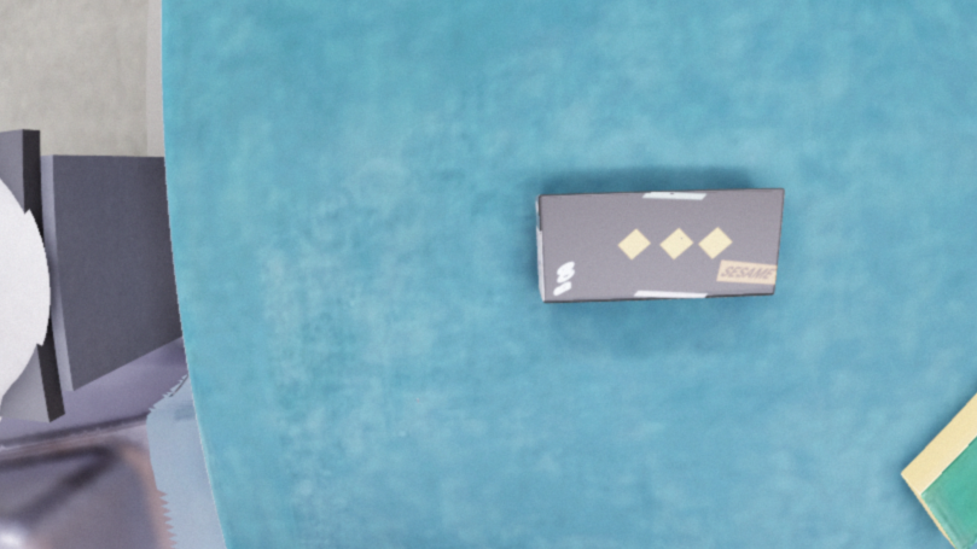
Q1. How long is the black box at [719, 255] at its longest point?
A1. 0.11 m.

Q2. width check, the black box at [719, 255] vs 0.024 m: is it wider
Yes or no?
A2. Yes.

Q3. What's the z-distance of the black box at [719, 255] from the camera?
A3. 0.31 m.

